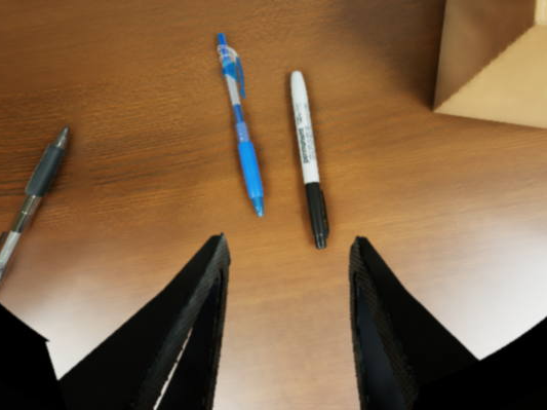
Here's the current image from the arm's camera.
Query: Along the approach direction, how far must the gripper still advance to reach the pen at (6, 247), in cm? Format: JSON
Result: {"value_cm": 6.3}
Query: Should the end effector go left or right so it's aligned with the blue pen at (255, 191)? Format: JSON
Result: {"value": "left"}
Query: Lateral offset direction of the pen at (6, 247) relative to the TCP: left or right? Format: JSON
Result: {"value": "left"}
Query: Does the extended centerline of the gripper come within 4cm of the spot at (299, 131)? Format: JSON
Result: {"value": true}
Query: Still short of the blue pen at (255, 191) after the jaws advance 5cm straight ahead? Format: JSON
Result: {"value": true}
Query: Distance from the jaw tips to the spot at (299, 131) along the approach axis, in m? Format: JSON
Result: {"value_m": 0.126}
